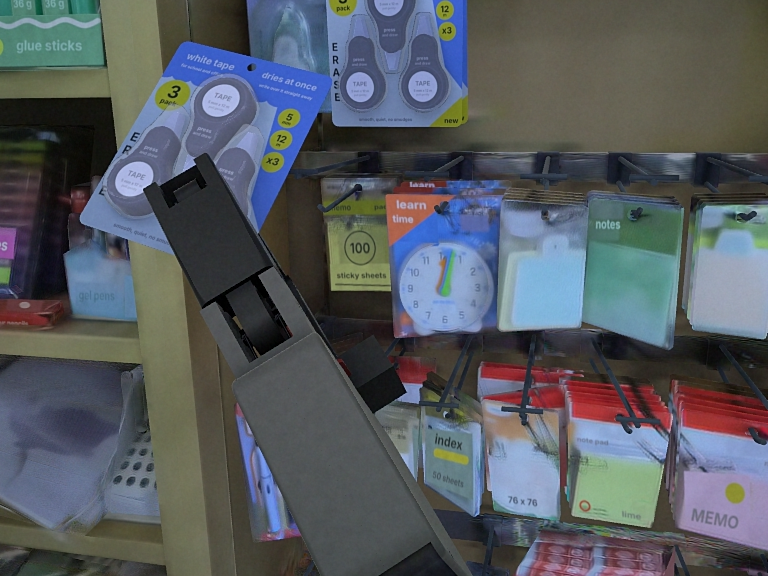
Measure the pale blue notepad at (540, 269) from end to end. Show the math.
Real size: about 11.7 cm
Opposite edges: (536, 329), (545, 202)
Size in pixels = sqrt((545 - 536)^2 + (329 - 202)^2) = 127 px
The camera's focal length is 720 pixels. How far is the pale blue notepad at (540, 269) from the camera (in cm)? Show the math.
Depth = focal length * real size / size in pixels = 720 * 11.7 / 127 = 66.3 cm
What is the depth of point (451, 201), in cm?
67.4
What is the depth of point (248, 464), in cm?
75.9
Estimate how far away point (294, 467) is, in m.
0.290
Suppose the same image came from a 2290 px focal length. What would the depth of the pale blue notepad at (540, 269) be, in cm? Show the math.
Depth = focal length * real size / size in pixels = 2290 * 11.7 / 127 = 211.0 cm
